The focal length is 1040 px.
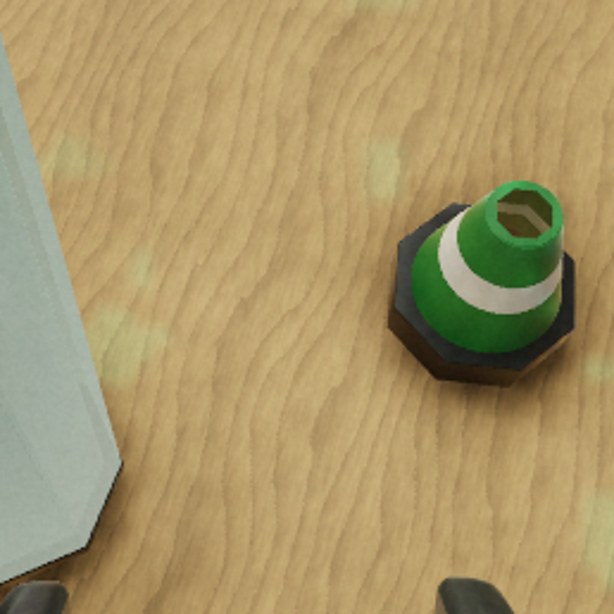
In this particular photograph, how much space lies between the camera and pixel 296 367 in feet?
0.64

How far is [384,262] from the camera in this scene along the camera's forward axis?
0.675ft

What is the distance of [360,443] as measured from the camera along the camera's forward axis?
0.621 ft

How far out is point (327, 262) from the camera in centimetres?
20.5

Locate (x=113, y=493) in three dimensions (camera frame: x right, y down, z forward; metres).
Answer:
(-0.034, 0.033, 0.180)

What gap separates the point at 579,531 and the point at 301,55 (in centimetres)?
11.2

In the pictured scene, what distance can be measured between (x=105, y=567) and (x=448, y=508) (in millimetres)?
62

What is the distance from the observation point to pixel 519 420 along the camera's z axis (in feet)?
0.64

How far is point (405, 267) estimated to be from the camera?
19.5 cm

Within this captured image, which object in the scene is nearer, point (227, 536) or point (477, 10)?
point (227, 536)

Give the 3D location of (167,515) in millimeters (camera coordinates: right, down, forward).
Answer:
(-25, 37, 180)

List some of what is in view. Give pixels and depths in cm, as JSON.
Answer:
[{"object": "green cone", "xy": [503, 262], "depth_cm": 17.3}]

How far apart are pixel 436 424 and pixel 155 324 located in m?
0.06

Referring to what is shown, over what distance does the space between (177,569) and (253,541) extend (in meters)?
0.01

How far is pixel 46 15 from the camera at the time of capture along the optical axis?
0.737ft

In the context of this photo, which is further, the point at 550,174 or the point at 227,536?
the point at 550,174

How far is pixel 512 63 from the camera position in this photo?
22.9 cm
